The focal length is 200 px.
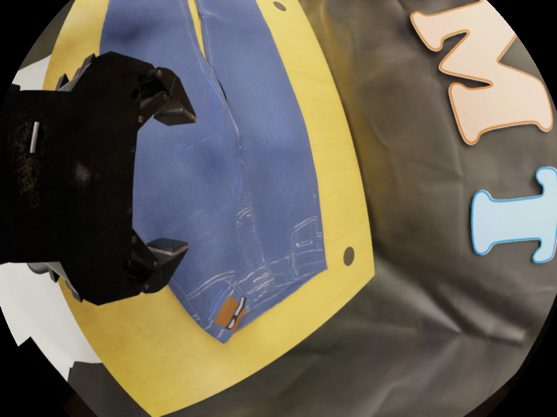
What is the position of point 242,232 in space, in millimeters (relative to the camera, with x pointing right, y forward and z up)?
(-63, 347, -42)

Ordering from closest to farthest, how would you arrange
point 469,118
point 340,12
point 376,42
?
point 469,118
point 376,42
point 340,12

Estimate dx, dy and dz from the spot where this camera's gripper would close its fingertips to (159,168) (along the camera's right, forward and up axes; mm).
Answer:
(-110, 121, 41)

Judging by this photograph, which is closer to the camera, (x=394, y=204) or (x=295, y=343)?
(x=295, y=343)

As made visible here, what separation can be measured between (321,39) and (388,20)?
1.224ft

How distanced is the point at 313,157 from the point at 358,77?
1.045ft

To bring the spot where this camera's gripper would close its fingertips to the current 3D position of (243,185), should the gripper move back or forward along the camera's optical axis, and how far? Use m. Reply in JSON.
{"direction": "forward", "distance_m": 0.178}

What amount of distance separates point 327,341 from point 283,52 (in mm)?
1143

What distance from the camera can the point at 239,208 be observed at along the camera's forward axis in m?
0.336

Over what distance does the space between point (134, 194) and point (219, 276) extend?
0.191m

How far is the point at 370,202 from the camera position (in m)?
0.635

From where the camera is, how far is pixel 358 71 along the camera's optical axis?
0.489 meters

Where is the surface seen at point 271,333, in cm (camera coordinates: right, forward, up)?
(-1.6, 39.1, -27.7)

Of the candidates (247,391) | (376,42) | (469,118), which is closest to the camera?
(469,118)

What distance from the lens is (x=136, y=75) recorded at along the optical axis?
2.84 inches

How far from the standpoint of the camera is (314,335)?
2.779ft

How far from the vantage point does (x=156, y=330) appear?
25.6cm

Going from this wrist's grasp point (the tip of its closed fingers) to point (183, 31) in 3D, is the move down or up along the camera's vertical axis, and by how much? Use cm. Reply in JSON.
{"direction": "up", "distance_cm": 36.0}

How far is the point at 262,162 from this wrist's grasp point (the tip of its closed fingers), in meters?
0.242

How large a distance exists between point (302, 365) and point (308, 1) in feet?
5.146

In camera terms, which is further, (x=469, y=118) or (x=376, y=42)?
(x=376, y=42)

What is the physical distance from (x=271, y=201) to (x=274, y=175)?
5.4 cm

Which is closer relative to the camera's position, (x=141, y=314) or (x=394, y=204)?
(x=141, y=314)

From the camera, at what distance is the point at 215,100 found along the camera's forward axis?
33.1 centimetres

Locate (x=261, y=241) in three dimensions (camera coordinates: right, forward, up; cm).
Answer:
(-3.1, 37.3, -6.2)

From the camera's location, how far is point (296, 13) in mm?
523

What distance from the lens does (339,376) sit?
0.590 metres
